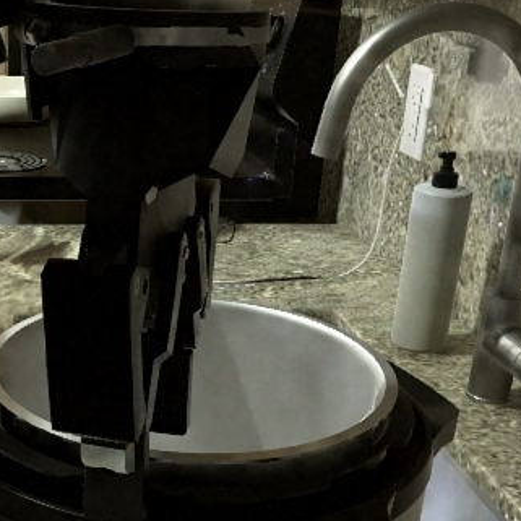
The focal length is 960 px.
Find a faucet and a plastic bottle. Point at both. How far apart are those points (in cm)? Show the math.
Faucet: at (487, 369), depth ≈ 92.3 cm
Plastic bottle: at (437, 237), depth ≈ 99.1 cm
Offset across the image ≈ 14.0 cm
Depth offset = 99.1 - 92.3 = 6.8 cm
Distance = √(offset across the image² + depth offset²) = √(14.0² + 6.8²) = 15.6 cm
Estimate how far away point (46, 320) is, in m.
0.284
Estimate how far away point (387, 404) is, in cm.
42.4
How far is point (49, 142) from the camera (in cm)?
176.6
